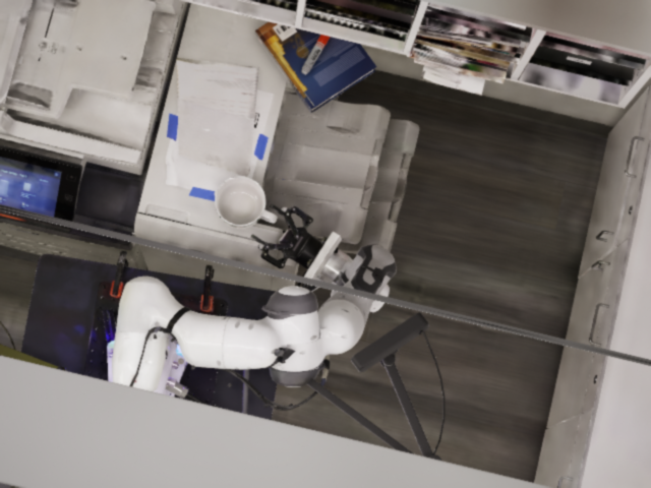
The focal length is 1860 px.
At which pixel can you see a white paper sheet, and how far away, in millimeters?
(182, 167), 4485 millimeters

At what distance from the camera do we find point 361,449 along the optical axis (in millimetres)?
3107

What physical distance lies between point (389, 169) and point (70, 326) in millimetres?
876

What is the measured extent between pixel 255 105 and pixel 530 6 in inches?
38.17

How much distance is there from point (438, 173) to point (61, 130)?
4.745 ft

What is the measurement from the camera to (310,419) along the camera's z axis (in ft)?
17.688

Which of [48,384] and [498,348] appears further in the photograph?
[498,348]

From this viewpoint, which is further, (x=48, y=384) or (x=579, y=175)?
(x=579, y=175)

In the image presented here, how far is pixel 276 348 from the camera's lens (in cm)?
390.9

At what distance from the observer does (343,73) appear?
4.494 metres

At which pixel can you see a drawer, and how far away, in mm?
[603,340], 4706 mm

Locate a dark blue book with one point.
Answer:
[320, 84]

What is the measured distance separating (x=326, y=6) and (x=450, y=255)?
5.496 ft

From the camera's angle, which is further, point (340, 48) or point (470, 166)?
point (470, 166)

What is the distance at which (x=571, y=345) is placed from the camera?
269.7 centimetres

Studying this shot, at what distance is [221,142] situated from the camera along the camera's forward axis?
14.759 feet

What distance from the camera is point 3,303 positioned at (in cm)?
541.3

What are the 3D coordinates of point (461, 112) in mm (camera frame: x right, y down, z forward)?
(406, -394, 5567)

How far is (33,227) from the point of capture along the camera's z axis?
15.558ft

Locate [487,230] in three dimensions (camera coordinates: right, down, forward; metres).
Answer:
(0.480, -0.041, 5.508)
